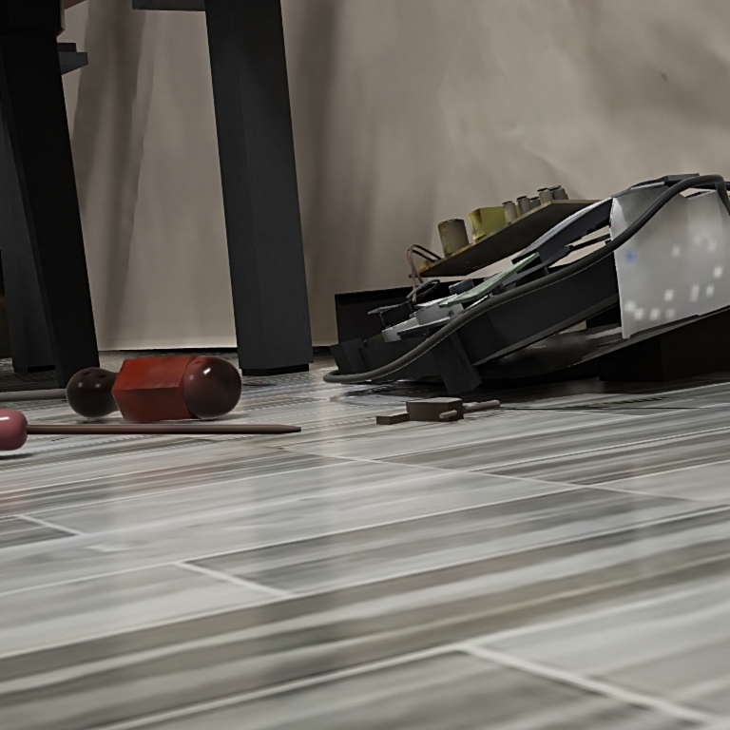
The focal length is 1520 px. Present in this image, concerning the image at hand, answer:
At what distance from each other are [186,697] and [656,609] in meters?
0.094

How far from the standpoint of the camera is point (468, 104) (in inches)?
45.08

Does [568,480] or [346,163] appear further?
[346,163]

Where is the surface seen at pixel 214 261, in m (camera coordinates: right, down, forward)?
(-0.161, -0.111, 1.633)

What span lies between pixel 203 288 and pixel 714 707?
1460 millimetres

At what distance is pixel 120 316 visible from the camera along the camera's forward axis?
1904 millimetres

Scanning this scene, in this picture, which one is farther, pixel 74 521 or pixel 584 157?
pixel 584 157

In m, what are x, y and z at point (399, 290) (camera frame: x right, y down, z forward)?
(0.023, -0.049, 1.009)

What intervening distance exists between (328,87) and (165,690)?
1.128 meters

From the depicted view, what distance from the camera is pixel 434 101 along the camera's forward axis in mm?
1189

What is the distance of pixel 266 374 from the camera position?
3.755ft

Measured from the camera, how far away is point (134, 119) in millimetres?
1789

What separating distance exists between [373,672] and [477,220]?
695 millimetres

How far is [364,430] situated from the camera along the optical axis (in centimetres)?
68.7

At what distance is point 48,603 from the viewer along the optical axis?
0.355 meters

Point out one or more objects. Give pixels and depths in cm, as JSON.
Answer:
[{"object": "open black disc player", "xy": [638, 316], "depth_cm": 72.9}, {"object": "reddish-brown handled screwdriver", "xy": [177, 384], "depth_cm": 79.8}, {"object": "pink handled screwdriver", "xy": [20, 429], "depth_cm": 69.2}]

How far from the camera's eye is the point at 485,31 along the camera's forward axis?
1114 millimetres

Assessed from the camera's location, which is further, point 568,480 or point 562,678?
point 568,480
